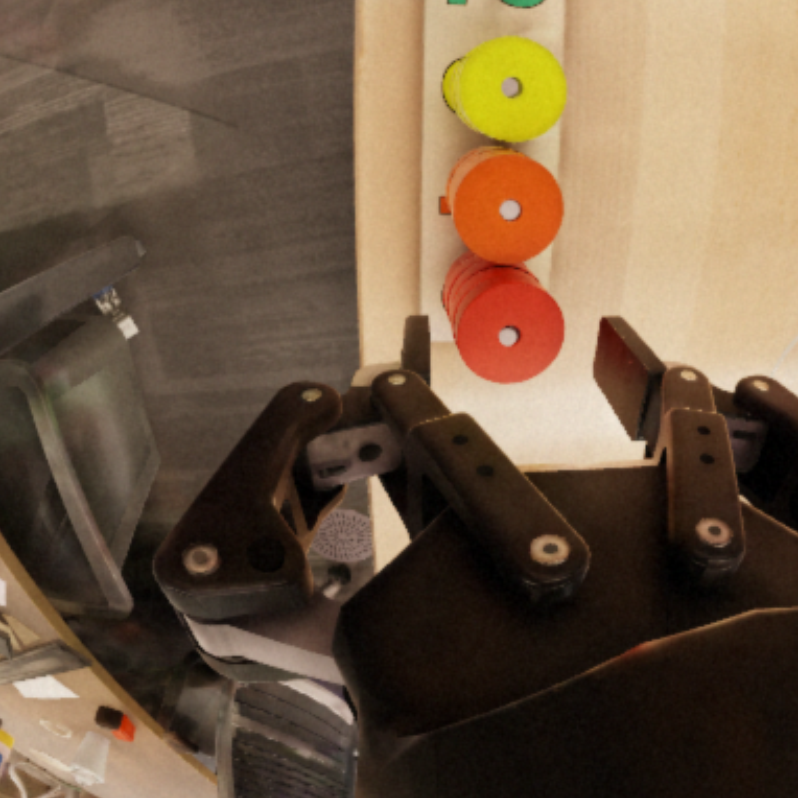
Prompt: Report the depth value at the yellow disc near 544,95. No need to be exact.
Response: about 0.16 metres

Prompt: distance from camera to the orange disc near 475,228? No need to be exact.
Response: about 0.17 metres

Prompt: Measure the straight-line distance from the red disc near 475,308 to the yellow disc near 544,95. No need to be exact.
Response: about 0.08 metres

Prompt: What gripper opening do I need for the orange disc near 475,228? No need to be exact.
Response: about 0.04 metres

